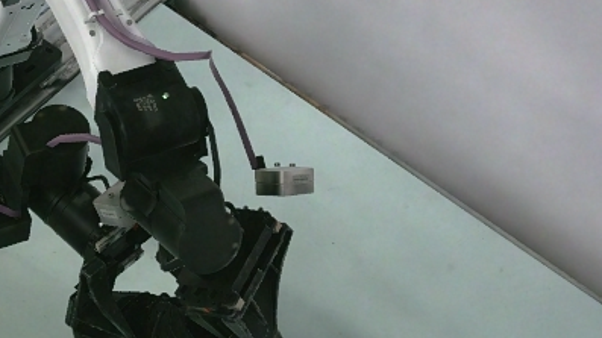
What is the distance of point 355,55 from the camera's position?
1829mm

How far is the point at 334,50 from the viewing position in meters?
1.848

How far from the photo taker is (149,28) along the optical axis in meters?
1.896

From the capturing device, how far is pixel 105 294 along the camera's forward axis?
1407mm

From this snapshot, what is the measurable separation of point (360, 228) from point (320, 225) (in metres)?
0.046

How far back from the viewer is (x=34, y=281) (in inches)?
65.60

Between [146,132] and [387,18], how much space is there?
0.570 meters

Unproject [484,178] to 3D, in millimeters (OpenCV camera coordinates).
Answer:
(215, 11, 1824)

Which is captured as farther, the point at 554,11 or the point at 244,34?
the point at 244,34

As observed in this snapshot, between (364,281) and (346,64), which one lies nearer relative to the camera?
(364,281)

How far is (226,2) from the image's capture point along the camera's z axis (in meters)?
1.919

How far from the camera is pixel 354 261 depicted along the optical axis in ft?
5.729

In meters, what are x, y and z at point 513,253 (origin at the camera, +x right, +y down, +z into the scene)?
(0.244, 0.098, 1.787)

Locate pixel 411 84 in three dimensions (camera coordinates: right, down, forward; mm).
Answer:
(128, -98, 1799)

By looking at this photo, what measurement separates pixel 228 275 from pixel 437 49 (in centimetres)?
51.0

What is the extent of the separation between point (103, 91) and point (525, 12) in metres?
0.542

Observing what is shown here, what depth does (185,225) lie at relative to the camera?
1.220 m

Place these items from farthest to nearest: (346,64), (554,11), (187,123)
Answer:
(346,64)
(554,11)
(187,123)

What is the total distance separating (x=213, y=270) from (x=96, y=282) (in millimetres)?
185

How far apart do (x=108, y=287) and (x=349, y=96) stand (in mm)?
566

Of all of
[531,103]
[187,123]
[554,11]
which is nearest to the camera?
[187,123]

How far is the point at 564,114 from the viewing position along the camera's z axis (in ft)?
5.491
